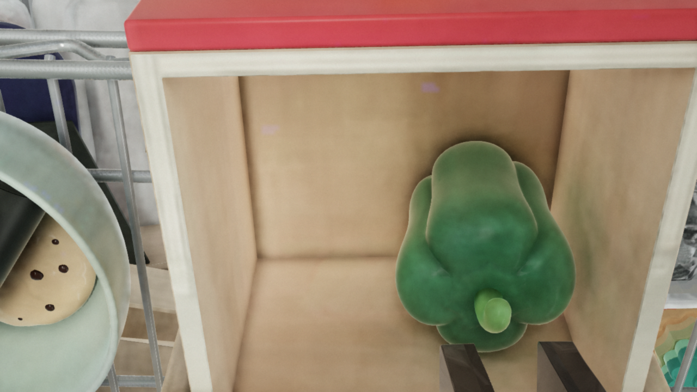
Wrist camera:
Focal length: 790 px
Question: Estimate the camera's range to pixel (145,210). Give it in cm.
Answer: 79.4

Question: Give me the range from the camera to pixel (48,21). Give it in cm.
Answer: 67.6

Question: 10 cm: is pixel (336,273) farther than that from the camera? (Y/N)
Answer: Y

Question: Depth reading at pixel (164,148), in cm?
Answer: 15.9

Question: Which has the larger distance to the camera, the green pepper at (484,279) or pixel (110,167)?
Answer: pixel (110,167)

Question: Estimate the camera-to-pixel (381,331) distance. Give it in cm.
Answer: 24.6

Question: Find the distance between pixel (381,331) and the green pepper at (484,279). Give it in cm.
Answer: 4.7

